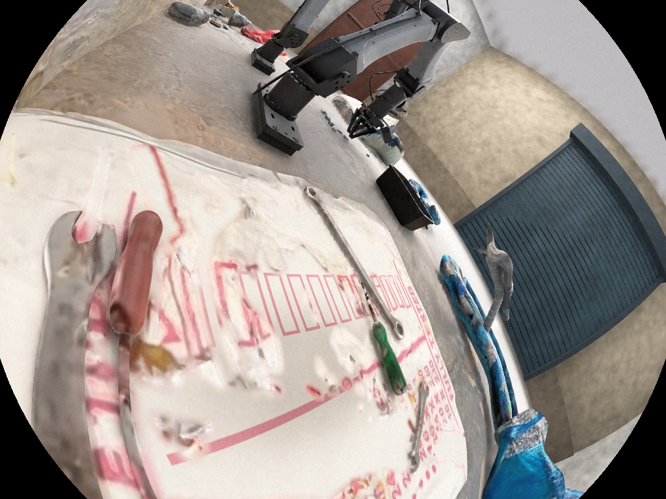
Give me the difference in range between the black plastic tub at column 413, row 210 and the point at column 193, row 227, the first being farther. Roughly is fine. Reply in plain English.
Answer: About 38cm.
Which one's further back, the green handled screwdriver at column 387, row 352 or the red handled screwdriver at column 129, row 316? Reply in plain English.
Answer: It's the green handled screwdriver.
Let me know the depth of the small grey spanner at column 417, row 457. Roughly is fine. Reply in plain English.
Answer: Looks like 18cm.
